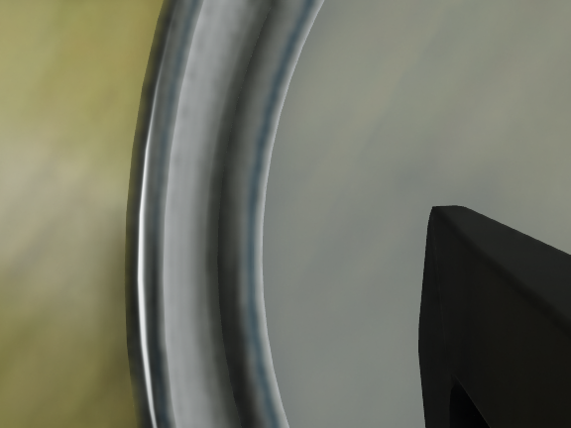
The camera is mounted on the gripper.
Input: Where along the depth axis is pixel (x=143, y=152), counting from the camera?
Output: 7 cm.
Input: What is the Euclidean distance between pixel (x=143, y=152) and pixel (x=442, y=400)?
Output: 3 cm.
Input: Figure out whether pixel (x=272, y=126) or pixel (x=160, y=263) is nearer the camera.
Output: Pixel (x=160, y=263).
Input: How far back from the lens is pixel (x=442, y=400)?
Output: 6 cm.
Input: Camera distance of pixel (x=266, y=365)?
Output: 10 cm.
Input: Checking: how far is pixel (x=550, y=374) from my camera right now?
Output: 4 cm.
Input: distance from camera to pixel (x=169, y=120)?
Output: 7 cm.
